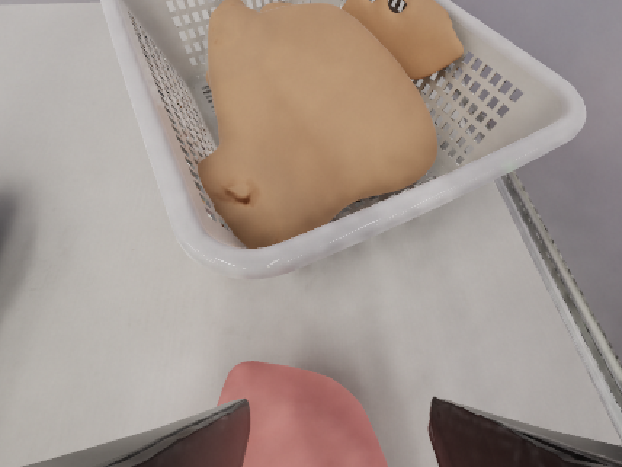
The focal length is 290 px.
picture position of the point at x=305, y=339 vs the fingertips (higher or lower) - higher
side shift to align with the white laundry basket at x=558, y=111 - right by 15.0 centimeters
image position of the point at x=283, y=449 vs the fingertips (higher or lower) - lower
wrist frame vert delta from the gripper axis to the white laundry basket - up by 8.7 centimeters
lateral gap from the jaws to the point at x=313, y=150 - left by 1.1 centimeters
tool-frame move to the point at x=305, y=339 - left by 1.7 centimeters, down by 7.1 centimeters, forward by 10.9 centimeters
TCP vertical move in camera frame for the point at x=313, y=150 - up
